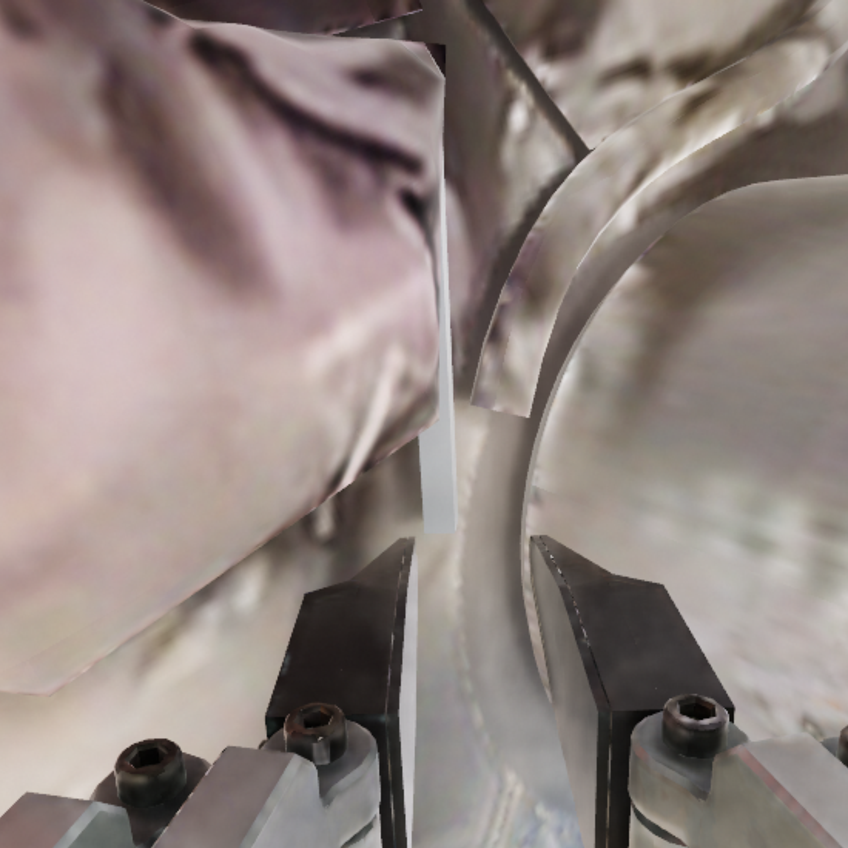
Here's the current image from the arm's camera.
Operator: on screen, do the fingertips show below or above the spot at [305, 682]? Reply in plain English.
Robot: The fingertips appear above the spot at [305, 682] in the image.
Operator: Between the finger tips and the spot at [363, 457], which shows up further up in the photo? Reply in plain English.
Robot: The spot at [363, 457] is further up in the photo.
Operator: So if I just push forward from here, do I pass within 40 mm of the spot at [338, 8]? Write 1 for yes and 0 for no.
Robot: 0
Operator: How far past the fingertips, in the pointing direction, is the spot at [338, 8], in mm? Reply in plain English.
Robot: Counting only the direction the gripper points, the spot at [338, 8] is ahead of the jaw tips by 15 mm.
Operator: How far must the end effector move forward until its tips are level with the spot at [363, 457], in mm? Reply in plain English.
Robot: For the fingertips to be even with the spot at [363, 457], the arm must advance 6 mm.
